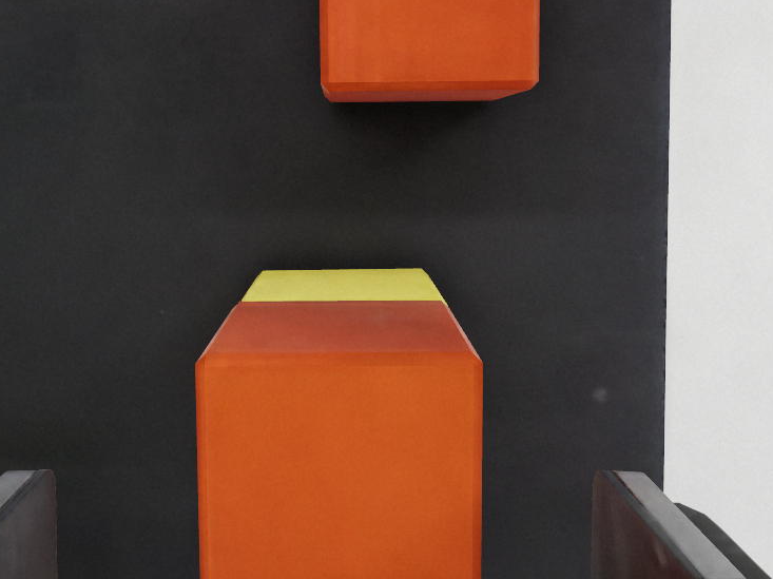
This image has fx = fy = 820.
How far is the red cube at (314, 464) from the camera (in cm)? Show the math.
Actual size ≈ 4.9 cm
Endpoints: (197, 464), (481, 464)
Apparent size = 481 - 197 = 284 px
Distance from the camera = focal length * actual size / apparent size = 820 * 4.9 / 284 = 14.1 cm
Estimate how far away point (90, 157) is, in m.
0.24
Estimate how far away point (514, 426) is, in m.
0.24
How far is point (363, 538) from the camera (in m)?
0.14
